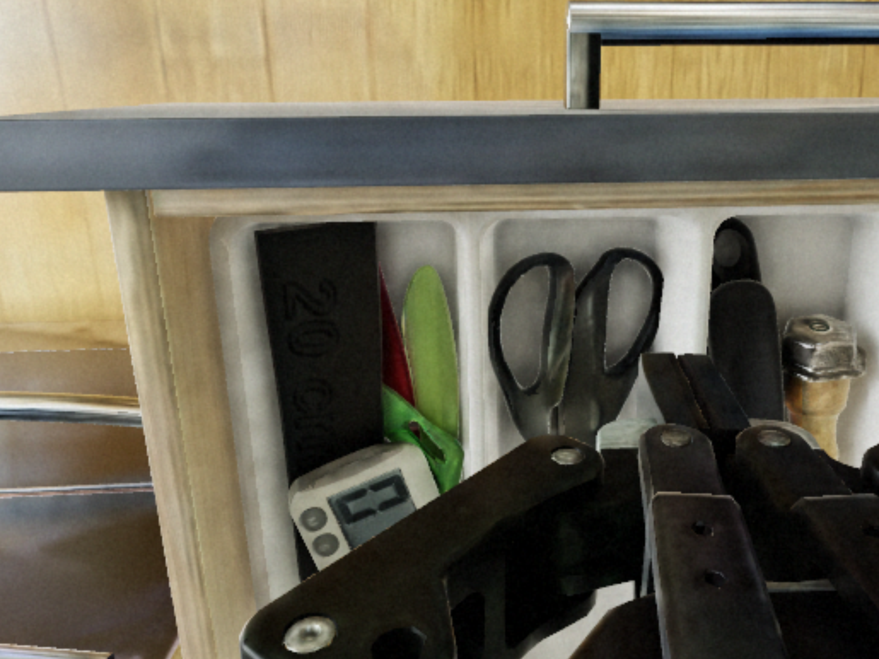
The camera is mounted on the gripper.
Before grasping the green utensil at <424, 318>, should you move the gripper right?

no

What's the planar correction from the current tool axis to the drawer at <593, 140>? Reply in plain English.

The in-plane displacement between the gripper axis and the drawer at <593, 140> amounts to 0.013 m to the left and 0.047 m up.

How far to go forward till I'm level with the green utensil at <424, 318>? Reply in plain English.

Counting only the direction the gripper points, the green utensil at <424, 318> is ahead of the jaw tips by 0.169 m.

What's the camera's distance to the point at <833, 400>? Reply in plain English.

The scene depth at the point at <833, 400> is 0.338 m.

To get the tool pointing straight at the black scissors at <555, 398>, which way do I go and by how much? Reply in plain English.

Centering the claw on the black scissors at <555, 398> means moving it 0.020 m to the left and 0.077 m down.

